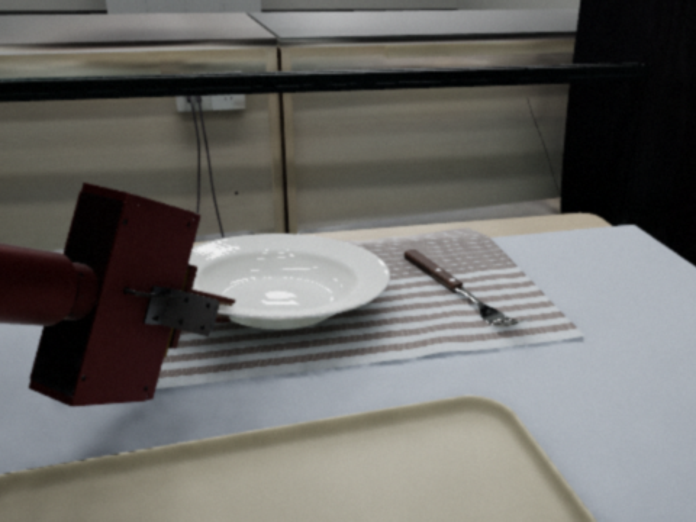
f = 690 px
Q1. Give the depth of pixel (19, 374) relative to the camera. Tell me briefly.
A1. Roughly 0.593m.

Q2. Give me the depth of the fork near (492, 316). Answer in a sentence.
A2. I'd estimate 0.660m.

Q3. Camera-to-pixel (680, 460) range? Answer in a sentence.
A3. Pixel (680, 460) sits about 0.482m away.

